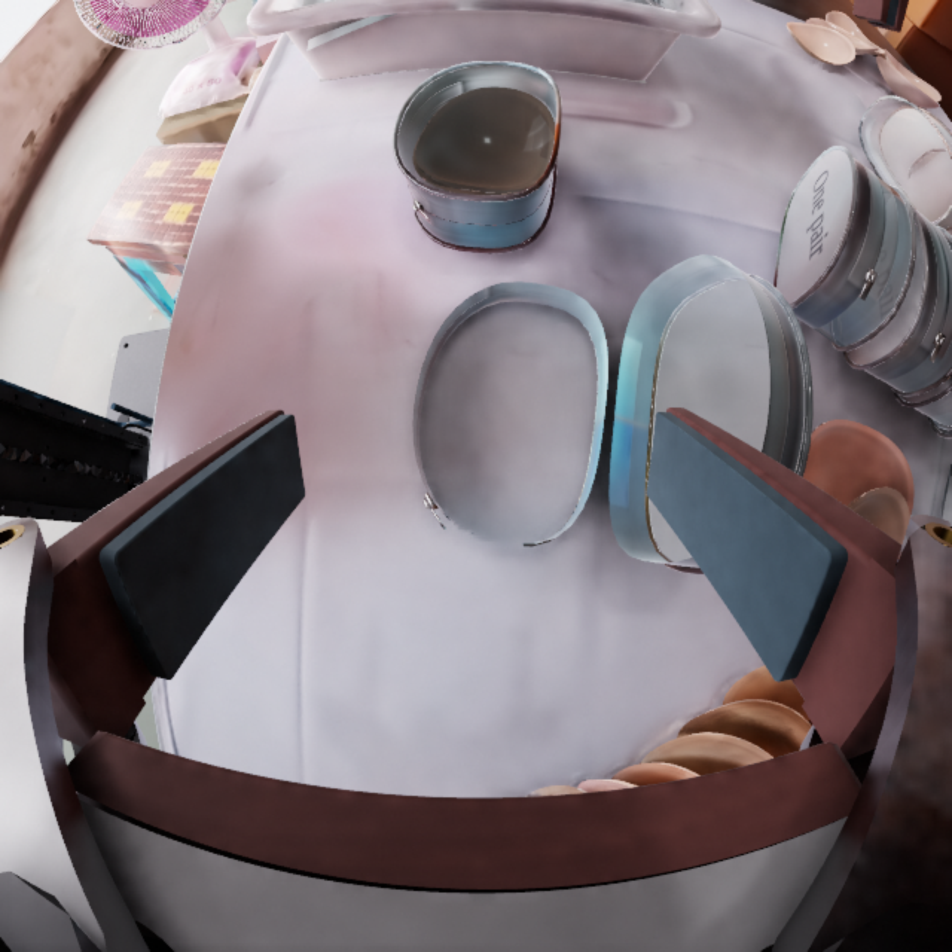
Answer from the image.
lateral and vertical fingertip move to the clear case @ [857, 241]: Right by 24 cm and up by 9 cm
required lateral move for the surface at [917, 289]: Right
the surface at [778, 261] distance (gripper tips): 35 cm
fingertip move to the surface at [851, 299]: Right by 24 cm, up by 6 cm and forward by 14 cm
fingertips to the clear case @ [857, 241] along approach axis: 13 cm
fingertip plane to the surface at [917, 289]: 13 cm
